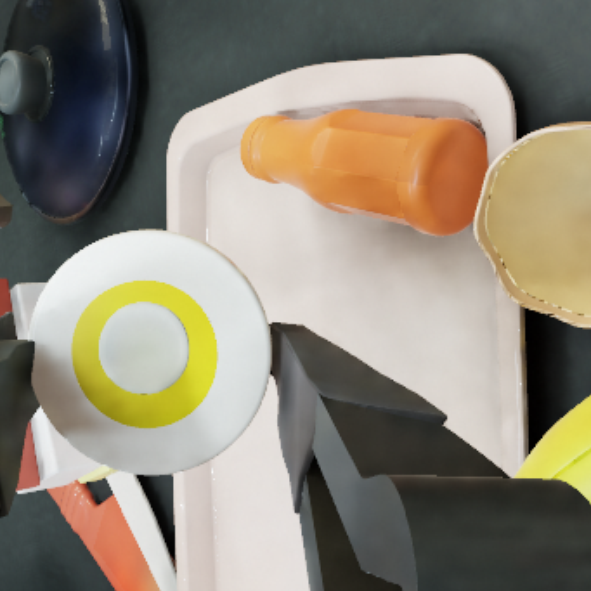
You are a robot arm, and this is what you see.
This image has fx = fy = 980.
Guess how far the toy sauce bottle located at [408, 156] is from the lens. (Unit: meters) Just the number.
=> 0.237
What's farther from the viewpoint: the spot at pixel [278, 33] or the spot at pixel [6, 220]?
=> spot at pixel [278, 33]
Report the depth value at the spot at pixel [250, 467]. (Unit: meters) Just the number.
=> 0.338
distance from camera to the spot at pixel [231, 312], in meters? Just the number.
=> 0.154
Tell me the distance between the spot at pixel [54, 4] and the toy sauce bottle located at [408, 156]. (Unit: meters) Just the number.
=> 0.222
